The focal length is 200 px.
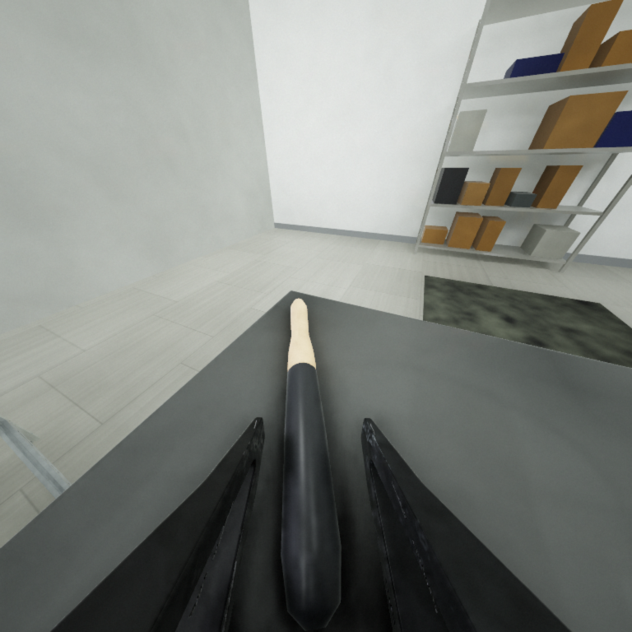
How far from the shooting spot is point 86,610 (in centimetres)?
3.2

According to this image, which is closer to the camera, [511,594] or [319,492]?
[511,594]

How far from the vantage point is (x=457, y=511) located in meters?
0.09

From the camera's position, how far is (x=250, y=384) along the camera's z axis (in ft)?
0.44

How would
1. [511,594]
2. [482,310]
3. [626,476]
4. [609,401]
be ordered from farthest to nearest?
[482,310], [609,401], [626,476], [511,594]

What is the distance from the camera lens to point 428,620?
0.184 ft

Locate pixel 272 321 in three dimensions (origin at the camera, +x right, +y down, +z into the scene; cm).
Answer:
(-4.1, 0.5, 19.0)

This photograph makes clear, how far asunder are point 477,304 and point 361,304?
3.023ft

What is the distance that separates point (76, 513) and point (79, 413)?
129.2 cm

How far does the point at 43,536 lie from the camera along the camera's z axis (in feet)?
0.26

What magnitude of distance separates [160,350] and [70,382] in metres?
0.39

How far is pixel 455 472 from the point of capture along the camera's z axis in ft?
0.31

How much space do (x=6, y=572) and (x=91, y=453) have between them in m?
1.10

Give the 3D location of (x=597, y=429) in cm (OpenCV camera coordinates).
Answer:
(15.5, 6.3, 11.1)

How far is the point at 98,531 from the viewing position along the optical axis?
0.08 metres

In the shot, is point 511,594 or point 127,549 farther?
point 127,549

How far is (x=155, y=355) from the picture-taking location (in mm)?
1164
